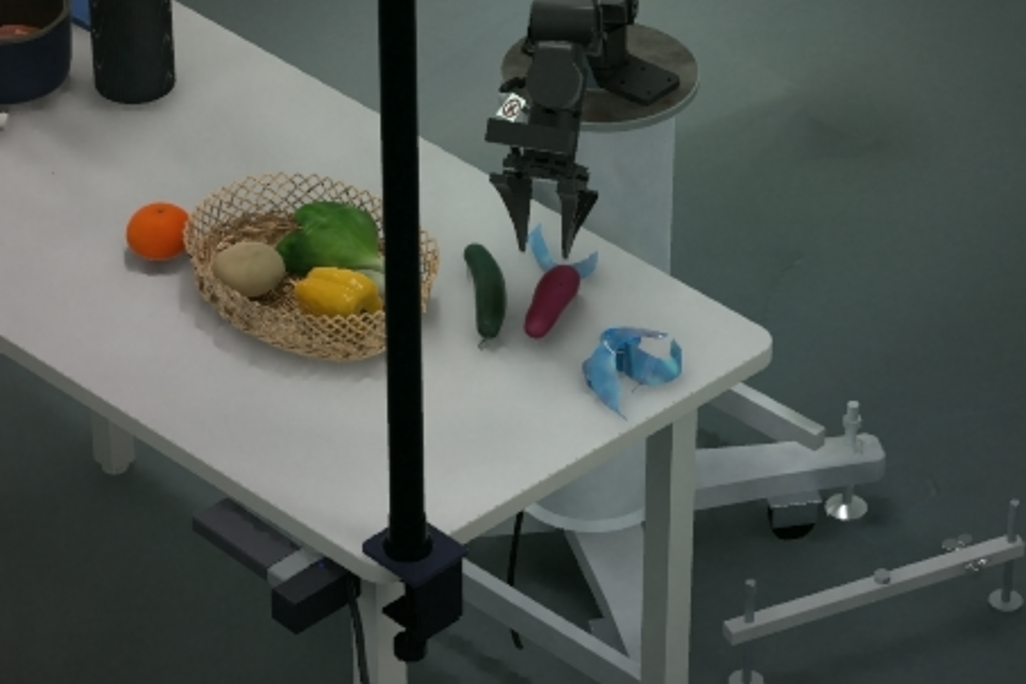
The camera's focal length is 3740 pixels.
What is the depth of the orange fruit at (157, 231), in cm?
438.5
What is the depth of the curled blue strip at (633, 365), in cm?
397.4
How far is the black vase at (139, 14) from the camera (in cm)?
439.4
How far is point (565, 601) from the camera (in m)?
4.858
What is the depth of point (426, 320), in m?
4.081
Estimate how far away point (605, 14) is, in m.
4.440
